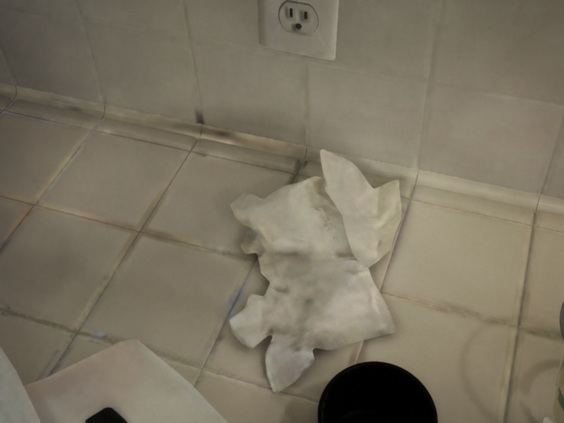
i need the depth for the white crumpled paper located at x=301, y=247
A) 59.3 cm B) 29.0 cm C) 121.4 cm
A) 59.3 cm
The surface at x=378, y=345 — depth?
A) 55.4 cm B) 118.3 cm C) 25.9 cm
A) 55.4 cm
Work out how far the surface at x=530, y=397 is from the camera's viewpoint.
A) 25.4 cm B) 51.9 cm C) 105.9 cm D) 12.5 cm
B) 51.9 cm
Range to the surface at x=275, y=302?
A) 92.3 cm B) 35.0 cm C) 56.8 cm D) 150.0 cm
C) 56.8 cm
